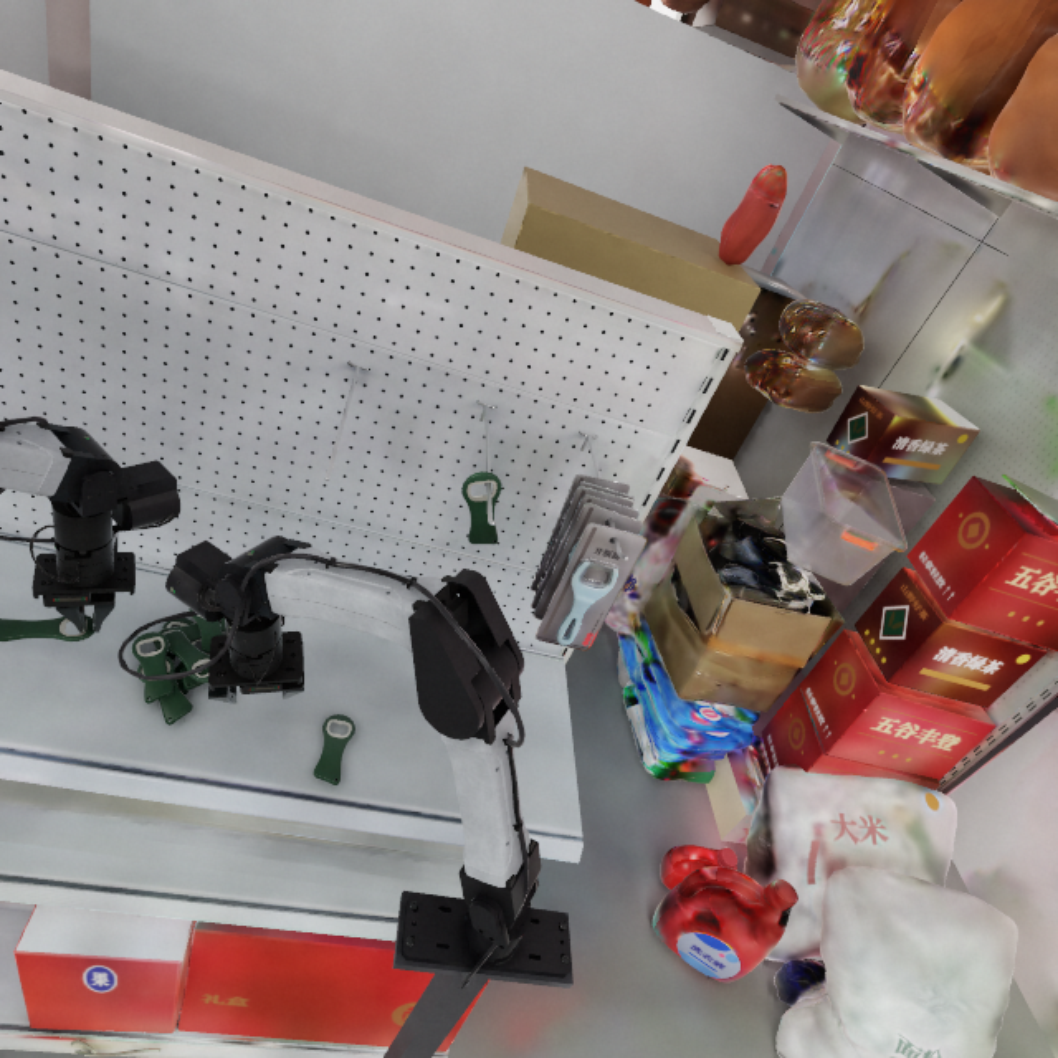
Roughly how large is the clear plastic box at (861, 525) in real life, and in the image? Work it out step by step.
Real size ≈ 38.3 cm
Endpoints: (783, 494), (907, 544)
Size in pixels = √((907 − 783)² + (544 − 494)²) = 134 px
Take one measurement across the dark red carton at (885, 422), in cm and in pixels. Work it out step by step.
Real size ≈ 38.1 cm
Endpoints: (848, 402), (956, 461)
Size in pixels = √((956 − 848)² + (461 − 402)²) = 123 px
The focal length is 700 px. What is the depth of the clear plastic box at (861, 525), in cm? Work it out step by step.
Depth = focal length × real size ÷ size in pixels = 700 × 38.3 ÷ 134 = 200.1 cm
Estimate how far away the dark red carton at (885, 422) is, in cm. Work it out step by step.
Depth = focal length × real size ÷ size in pixels = 700 × 38.1 ÷ 123 = 216.8 cm
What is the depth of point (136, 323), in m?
0.88
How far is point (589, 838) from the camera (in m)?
2.02
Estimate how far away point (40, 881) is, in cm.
99.1
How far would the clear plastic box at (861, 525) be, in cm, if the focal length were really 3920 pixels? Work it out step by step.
Depth = focal length × real size ÷ size in pixels = 3920 × 38.3 ÷ 134 = 1120.4 cm
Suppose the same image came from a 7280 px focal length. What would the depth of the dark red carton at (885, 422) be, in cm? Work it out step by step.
Depth = focal length × real size ÷ size in pixels = 7280 × 38.1 ÷ 123 = 2255.0 cm
